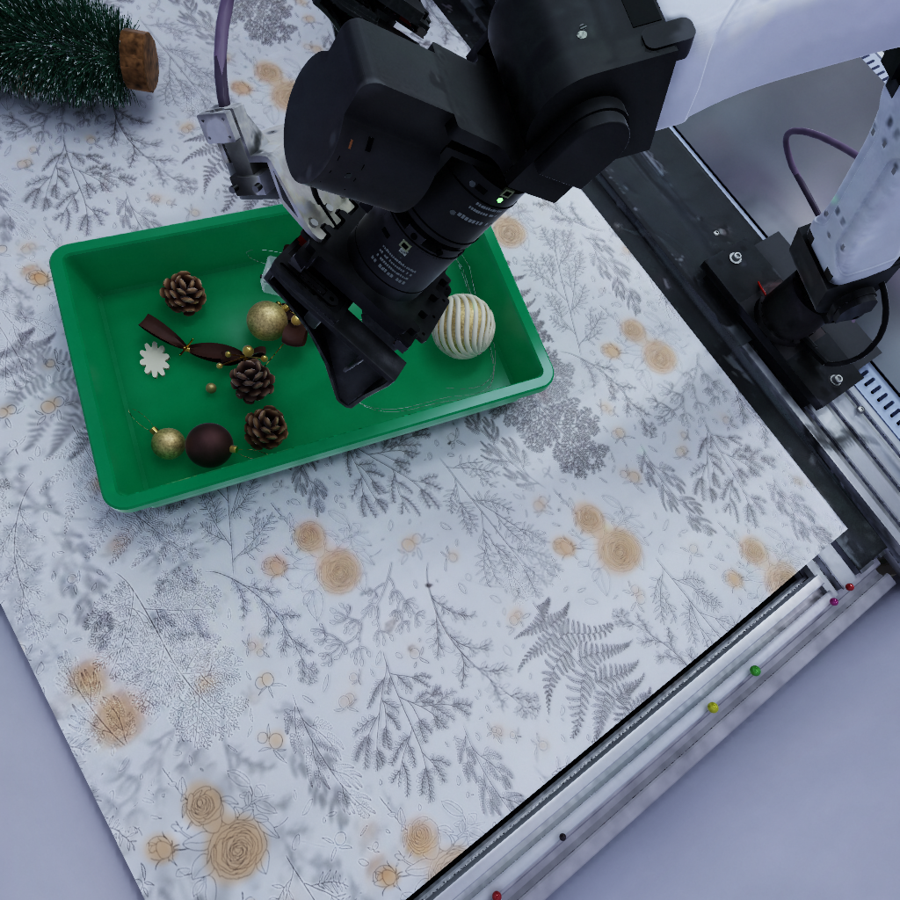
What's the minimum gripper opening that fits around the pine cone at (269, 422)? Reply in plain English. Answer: The width across the pine cone at (269, 422) works out to 0.038 meters.
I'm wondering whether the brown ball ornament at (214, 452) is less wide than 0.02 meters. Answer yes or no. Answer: No
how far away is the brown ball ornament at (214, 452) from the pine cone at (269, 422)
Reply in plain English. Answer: The real-world distance between the pine cone at (269, 422) and the brown ball ornament at (214, 452) is approximately 0.052 meters.
